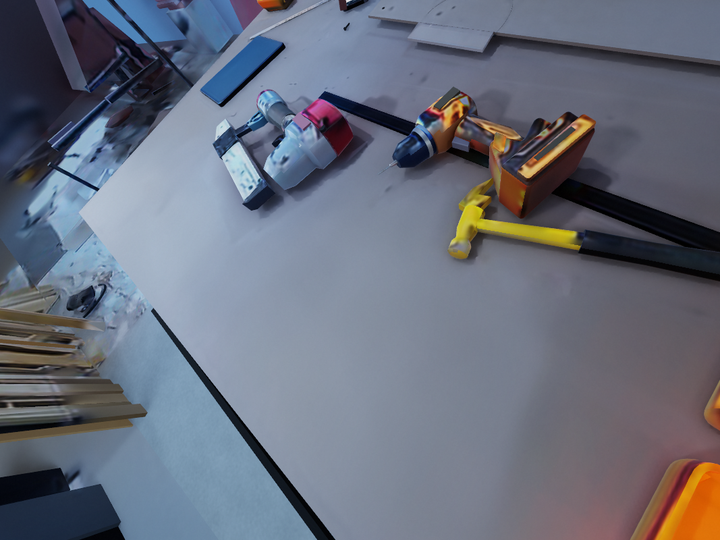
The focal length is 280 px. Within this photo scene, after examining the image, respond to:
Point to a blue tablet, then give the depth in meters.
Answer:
[233, 77], 0.868 meters

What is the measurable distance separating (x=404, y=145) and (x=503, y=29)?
0.310 meters

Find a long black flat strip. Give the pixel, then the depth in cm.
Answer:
(649, 216), 31.5 cm

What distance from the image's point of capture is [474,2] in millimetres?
553

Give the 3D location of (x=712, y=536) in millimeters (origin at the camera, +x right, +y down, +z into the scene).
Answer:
(276, 208, 205)

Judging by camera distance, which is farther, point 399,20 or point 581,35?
point 399,20

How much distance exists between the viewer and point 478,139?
0.405m

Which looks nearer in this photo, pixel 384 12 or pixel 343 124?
pixel 343 124

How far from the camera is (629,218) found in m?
0.322

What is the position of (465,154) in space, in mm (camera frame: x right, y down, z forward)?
(174, -187, 450)

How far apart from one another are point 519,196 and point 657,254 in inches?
5.90

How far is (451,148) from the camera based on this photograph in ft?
1.530

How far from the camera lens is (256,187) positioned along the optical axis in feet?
1.847

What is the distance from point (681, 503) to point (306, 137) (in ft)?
1.982

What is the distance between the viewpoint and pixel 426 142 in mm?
436

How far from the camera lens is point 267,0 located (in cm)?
94.6

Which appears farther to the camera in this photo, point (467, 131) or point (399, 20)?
point (399, 20)

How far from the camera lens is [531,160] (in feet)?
1.032

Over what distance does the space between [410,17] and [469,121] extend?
0.395 metres
